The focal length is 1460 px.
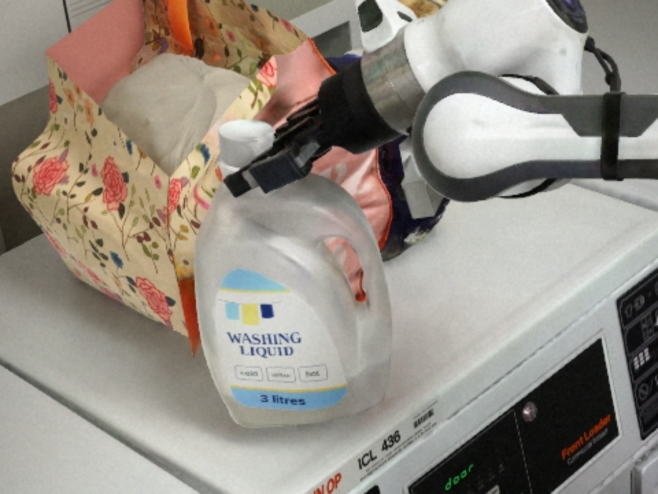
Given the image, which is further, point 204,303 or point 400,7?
point 204,303

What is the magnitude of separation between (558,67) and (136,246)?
551 mm

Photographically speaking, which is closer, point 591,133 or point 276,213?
point 591,133

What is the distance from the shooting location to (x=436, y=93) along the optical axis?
1119 millimetres

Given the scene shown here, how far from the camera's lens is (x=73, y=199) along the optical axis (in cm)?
159.9

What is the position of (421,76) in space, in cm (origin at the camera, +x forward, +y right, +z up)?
(120.8, 7.6, 14.1)

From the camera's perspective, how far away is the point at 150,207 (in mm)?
1513

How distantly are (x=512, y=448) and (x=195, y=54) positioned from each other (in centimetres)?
58.9

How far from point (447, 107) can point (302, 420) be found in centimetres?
44.5

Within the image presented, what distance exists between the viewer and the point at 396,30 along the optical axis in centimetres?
123.7

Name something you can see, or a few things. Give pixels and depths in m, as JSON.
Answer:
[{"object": "white laundry detergent jug", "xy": [257, 335], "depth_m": 1.388}]

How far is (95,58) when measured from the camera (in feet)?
5.693

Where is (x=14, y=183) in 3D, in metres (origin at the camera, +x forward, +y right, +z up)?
(1.673, -0.362, 0.073)

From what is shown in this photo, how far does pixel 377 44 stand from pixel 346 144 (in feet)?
0.305

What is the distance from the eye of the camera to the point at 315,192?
4.468 ft

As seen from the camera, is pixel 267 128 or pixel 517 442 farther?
pixel 517 442

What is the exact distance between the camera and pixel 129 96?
1608 mm

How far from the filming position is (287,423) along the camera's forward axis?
1434 mm
